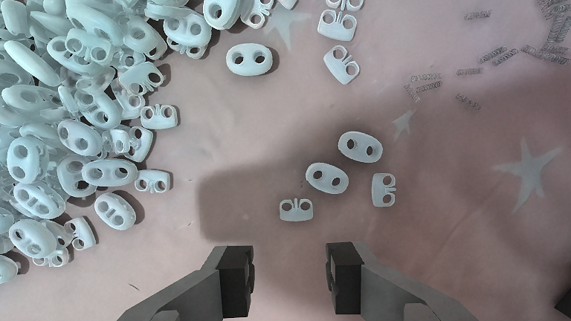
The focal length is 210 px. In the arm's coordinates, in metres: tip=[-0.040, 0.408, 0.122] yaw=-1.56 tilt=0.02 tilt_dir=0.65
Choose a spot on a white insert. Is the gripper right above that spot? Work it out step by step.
White insert: pixel (299, 213)
Spot straight below the gripper: (289, 227)
Gap right in the picture ≈ 0.005 m
Gap up in the picture ≈ 0.009 m
Picture right, in the arm's axes = (cos(yaw), sin(yaw)) = (cos(-1.56), sin(-1.56)) = (0.011, -1.000)
Picture up, in the arm's axes = (-sin(yaw), cos(yaw)) = (1.000, 0.011)
Move = gap right · picture right + gap up · picture up = 0.005 · (0.011, -1.000) + 0.009 · (1.000, 0.011) = (0.009, -0.005) m
Goal = tip + move = (-0.040, 0.408) + (0.009, -0.005) = (-0.031, 0.403) m
Length of the move = √(0.009² + (-0.005)²) = 0.010 m
Lined up (within 0.02 m)? 0.010 < 0.02, so yes
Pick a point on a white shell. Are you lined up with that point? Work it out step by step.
White shell: pixel (326, 172)
Spot straight below the gripper: (289, 227)
Gap right in the picture ≈ 0.019 m
Gap up in the picture ≈ 0.032 m
Picture right, in the arm's axes = (cos(yaw), sin(yaw)) = (cos(-1.56), sin(-1.56)) = (0.011, -1.000)
Picture up, in the arm's axes = (-sin(yaw), cos(yaw)) = (1.000, 0.011)
Move = gap right · picture right + gap up · picture up = 0.019 · (0.011, -1.000) + 0.032 · (1.000, 0.011) = (0.032, -0.019) m
Goal = tip + move = (-0.040, 0.408) + (0.032, -0.019) = (-0.008, 0.389) m
Length of the move = √(0.032² + (-0.019)²) = 0.037 m
Lined up (within 0.02 m)? 0.037 ≥ 0.02, so no
